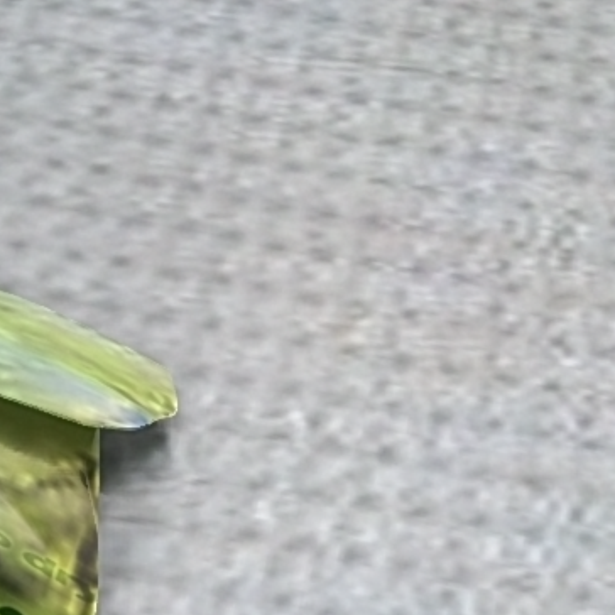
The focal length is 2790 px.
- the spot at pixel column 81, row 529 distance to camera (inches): 15
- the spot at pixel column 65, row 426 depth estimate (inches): 15
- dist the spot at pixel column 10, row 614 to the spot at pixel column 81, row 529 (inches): 1
